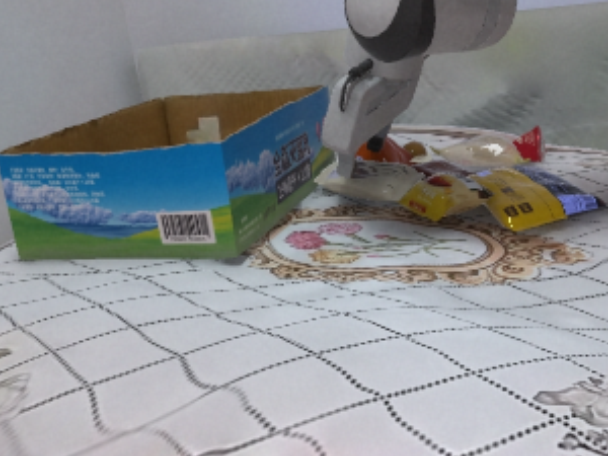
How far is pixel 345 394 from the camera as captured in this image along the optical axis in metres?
0.470

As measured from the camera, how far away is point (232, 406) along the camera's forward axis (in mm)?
476

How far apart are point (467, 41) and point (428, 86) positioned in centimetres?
129.2

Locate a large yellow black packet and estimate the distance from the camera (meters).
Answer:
(523, 187), 0.815 meters

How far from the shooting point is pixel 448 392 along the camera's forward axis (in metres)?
0.461

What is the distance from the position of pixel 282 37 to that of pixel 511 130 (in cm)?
69.0

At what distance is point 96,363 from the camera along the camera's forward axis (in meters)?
0.554

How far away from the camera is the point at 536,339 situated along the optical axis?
0.514 m

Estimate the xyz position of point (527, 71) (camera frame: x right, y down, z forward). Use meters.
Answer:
(0.569, -0.396, 1.876)

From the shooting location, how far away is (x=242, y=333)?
0.557 metres

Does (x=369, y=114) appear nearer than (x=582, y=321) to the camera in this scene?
No

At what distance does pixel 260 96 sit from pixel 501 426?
2.207 feet

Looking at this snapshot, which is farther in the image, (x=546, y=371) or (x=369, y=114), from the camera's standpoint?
(x=369, y=114)

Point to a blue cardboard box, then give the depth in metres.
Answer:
(187, 179), 0.696 metres

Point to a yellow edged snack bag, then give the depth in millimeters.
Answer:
(491, 144), 945 millimeters

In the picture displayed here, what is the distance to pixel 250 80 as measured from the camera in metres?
2.147

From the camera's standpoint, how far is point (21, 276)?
745 millimetres

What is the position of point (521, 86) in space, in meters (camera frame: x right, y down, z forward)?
(0.557, -0.363, 1.888)

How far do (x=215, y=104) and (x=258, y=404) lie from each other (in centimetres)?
63.6

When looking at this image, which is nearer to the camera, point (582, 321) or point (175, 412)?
point (175, 412)
